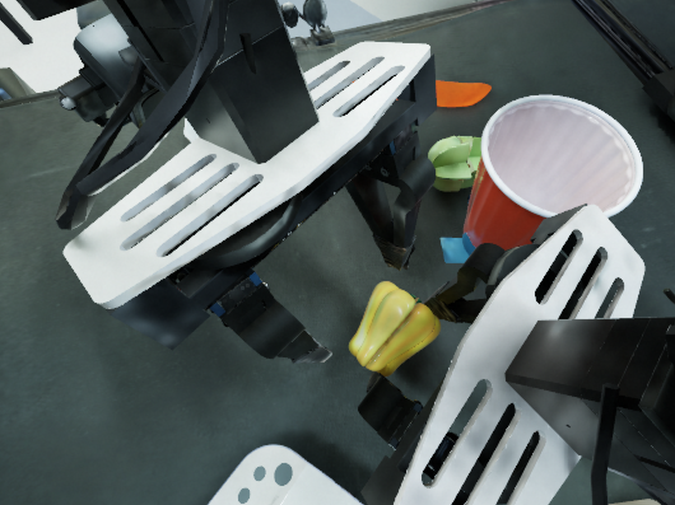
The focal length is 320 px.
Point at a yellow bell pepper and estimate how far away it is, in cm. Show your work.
Location: (373, 335)
Opposite edges: (355, 356), (400, 288)
Size in the image = √((400 - 355)² + (356 - 288)²) = 82 px
Real size ≈ 5.3 cm
Distance from the camera = focal length · real size / size in the image = 320 · 5.3 / 82 = 20.7 cm
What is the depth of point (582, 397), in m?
0.083
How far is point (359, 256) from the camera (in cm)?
29.1
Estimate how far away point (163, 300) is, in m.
0.091
